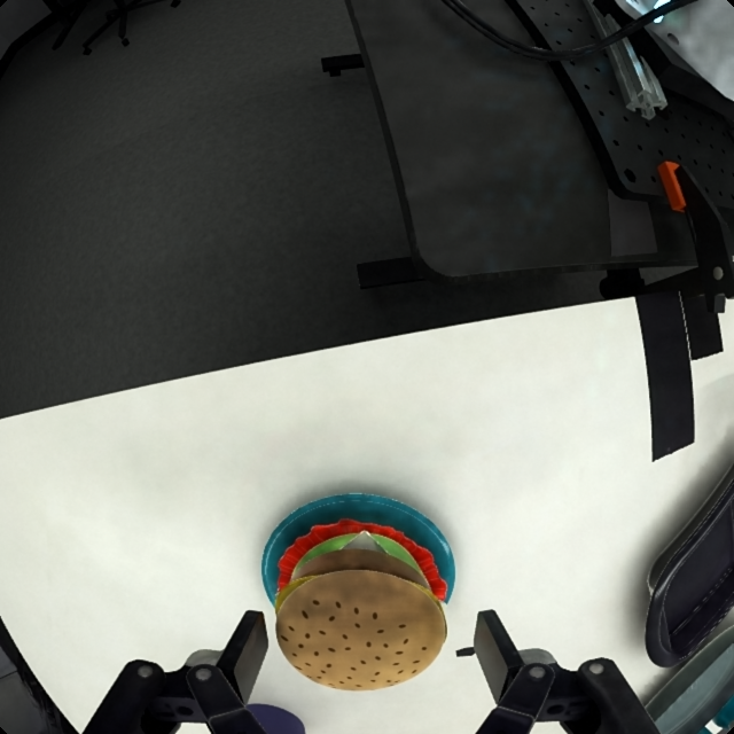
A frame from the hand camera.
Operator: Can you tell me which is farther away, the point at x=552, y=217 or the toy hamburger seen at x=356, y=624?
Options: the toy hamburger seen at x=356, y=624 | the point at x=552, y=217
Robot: the point at x=552, y=217
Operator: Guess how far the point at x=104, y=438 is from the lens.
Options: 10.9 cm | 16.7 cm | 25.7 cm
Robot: 16.7 cm
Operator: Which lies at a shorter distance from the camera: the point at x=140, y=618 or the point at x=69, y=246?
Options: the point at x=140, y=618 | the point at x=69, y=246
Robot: the point at x=140, y=618
